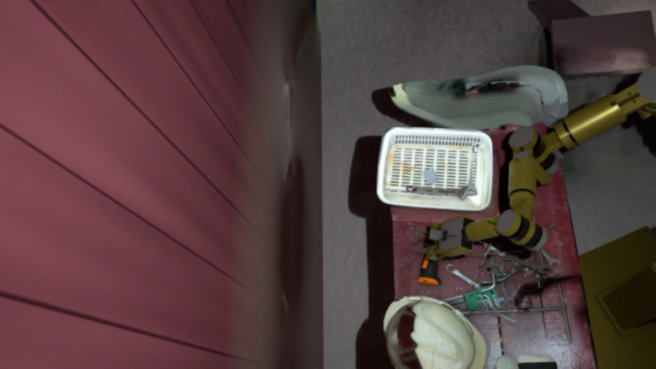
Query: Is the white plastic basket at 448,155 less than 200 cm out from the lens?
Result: Yes
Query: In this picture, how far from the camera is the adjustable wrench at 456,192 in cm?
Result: 163
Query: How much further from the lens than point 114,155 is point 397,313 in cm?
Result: 55
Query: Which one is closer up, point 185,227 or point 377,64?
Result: point 185,227
